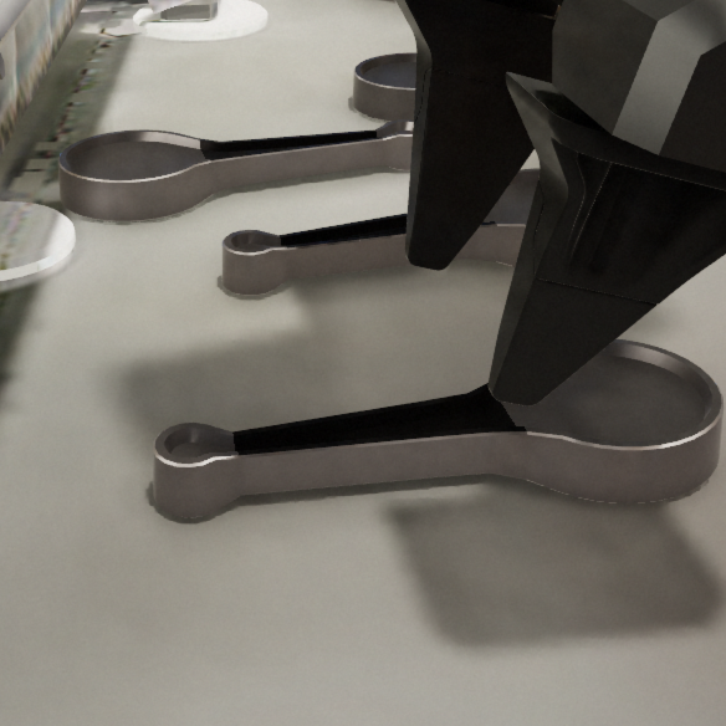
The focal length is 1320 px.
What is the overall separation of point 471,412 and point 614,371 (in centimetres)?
4.3

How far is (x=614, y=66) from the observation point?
20.2cm

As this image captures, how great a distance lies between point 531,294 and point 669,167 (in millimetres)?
45

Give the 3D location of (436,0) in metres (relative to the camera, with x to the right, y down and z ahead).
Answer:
(0.018, -0.088, 0.314)

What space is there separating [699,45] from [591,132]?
0.106 feet

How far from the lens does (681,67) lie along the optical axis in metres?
0.192

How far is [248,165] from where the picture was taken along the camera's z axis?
48.8 cm

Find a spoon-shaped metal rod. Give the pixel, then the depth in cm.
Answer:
[665, 441], 31.4 cm

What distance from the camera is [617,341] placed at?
35.7 centimetres

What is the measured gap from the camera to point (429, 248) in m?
0.339

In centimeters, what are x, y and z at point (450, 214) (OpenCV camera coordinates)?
(2.2, -3.8, 33.6)

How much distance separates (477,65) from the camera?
0.323 metres

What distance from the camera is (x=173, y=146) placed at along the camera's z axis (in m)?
0.500

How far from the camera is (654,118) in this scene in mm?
196
